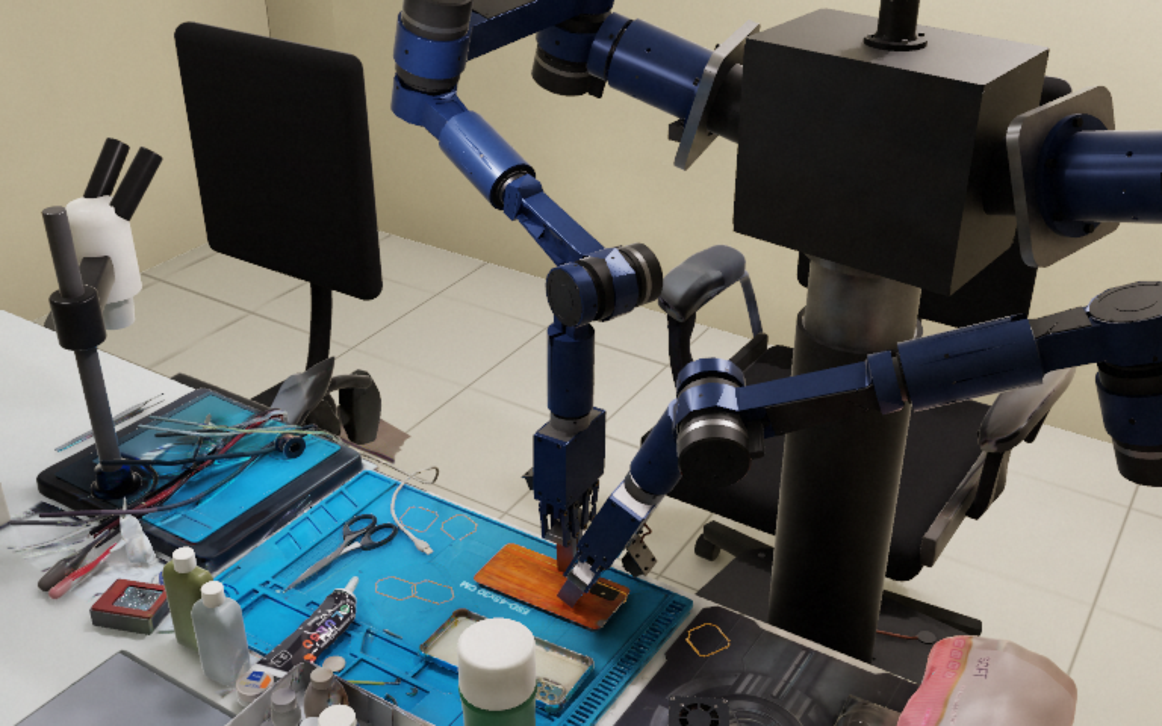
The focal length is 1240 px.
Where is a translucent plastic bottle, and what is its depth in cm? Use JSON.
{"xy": [215, 625], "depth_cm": 119.9}
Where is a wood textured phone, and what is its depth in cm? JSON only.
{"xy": [516, 581], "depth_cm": 136.3}
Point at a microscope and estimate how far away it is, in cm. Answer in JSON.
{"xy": [103, 260], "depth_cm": 147.6}
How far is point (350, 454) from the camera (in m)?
1.565
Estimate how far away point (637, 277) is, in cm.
122.0
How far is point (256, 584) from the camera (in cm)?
136.8
